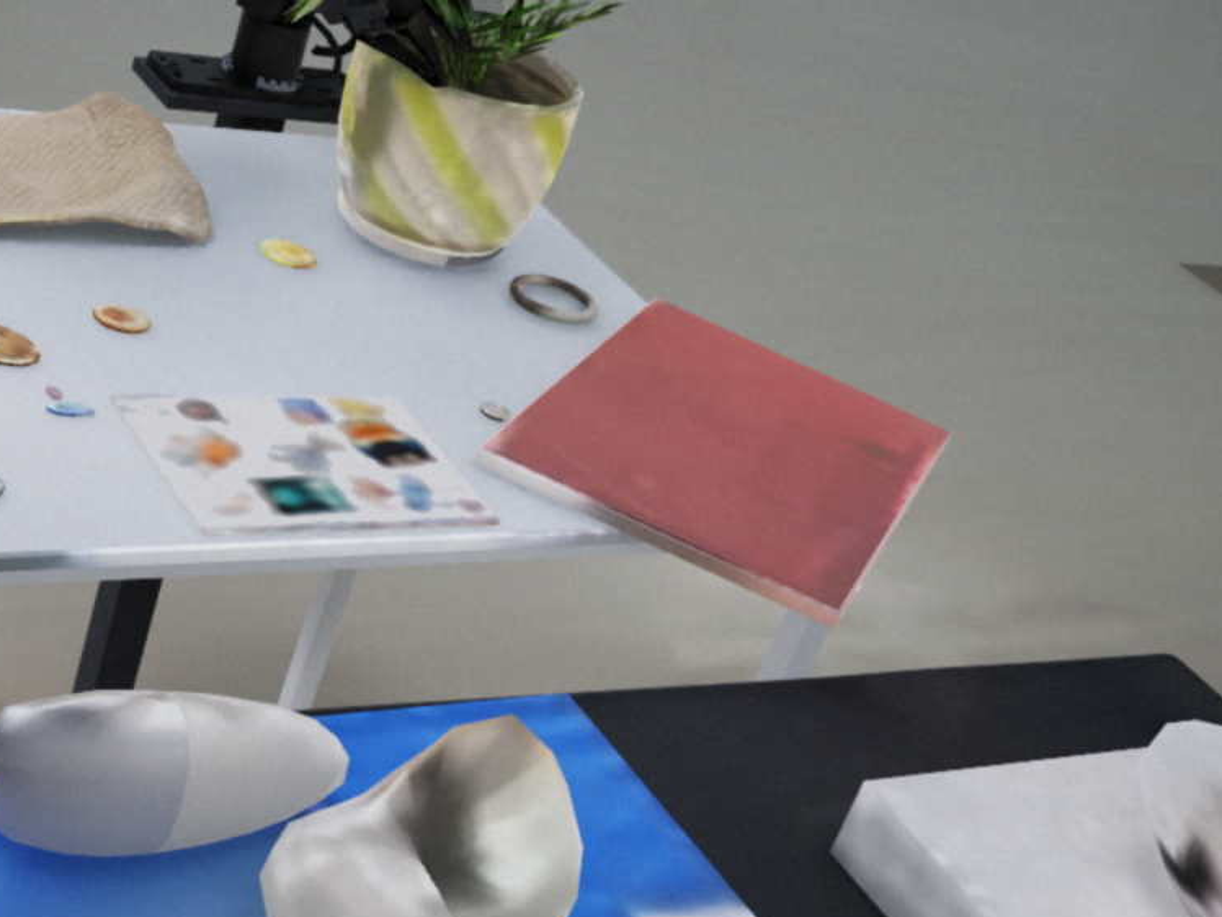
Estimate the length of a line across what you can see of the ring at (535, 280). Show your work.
Real size ≈ 7.4 cm
Opposite edges: (508, 284), (597, 314)
Size in the image = sqrt((597 - 508)^2 + (314 - 284)^2) = 94 px
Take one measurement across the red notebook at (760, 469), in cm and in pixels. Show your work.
Real size ≈ 26.2 cm
Opposite edges: (560, 377), (893, 531)
Size in the image = sqrt((893 - 560)^2 + (531 - 377)^2) = 367 px
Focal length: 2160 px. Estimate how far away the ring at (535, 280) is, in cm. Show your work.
Depth = focal length * real size / size in the image = 2160 * 7.4 / 94 = 170.0 cm
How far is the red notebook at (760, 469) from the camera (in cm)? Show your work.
Depth = focal length * real size / size in the image = 2160 * 26.2 / 367 = 154.2 cm
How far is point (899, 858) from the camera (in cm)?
118.6
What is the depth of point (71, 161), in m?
1.621
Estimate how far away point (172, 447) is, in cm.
133.5
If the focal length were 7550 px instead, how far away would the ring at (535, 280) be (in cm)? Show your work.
Depth = focal length * real size / size in the image = 7550 * 7.4 / 94 = 594.4 cm
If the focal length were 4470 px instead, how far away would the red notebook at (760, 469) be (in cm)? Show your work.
Depth = focal length * real size / size in the image = 4470 * 26.2 / 367 = 319.1 cm
